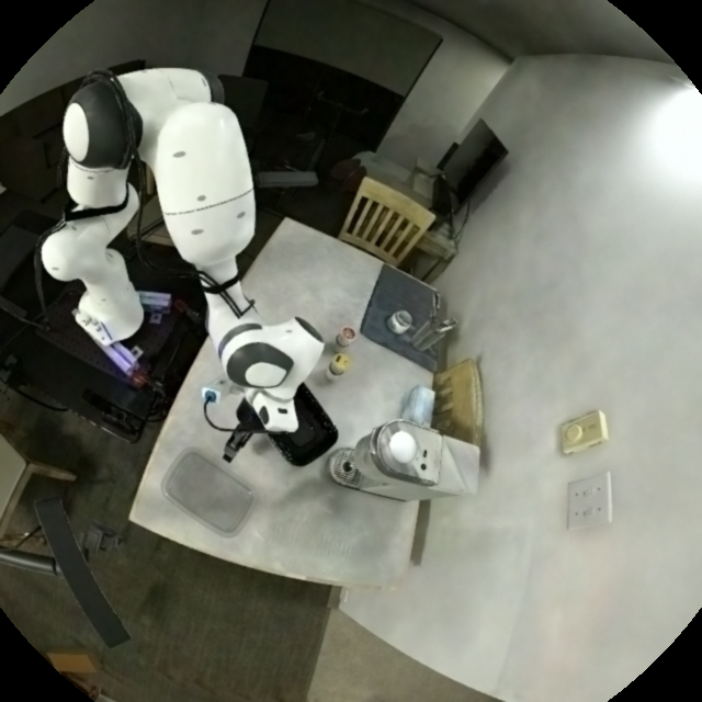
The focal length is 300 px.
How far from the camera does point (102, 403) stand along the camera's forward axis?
0.587m

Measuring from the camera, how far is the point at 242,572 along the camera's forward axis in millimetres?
1070

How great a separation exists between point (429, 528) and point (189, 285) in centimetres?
117.8

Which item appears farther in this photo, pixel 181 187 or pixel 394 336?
pixel 394 336

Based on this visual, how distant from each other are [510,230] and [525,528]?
4.092 ft

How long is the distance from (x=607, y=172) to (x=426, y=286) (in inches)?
36.83

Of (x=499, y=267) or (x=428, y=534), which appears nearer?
(x=428, y=534)

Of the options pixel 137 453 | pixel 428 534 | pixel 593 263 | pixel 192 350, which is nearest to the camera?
pixel 593 263

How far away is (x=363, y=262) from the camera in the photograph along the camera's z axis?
1210 mm

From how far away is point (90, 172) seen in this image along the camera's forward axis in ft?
0.832

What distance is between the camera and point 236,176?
25.2 centimetres

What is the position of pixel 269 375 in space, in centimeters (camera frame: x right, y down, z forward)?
(-12.6, 3.8, 45.0)

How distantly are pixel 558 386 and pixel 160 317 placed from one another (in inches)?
45.83

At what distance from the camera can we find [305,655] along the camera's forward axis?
0.927 meters

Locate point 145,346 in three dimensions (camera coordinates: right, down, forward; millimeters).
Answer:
(-584, -14, 712)

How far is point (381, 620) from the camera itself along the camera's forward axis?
0.830 meters

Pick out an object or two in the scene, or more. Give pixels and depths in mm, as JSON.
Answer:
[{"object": "clear lid", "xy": [230, 502], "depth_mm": 614}, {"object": "grey coffee maker", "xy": [380, 456], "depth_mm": 503}, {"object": "television", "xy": [466, 180], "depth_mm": 1512}, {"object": "wooden chair", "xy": [471, 392], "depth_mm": 938}]

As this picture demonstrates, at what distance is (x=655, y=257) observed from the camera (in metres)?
0.457
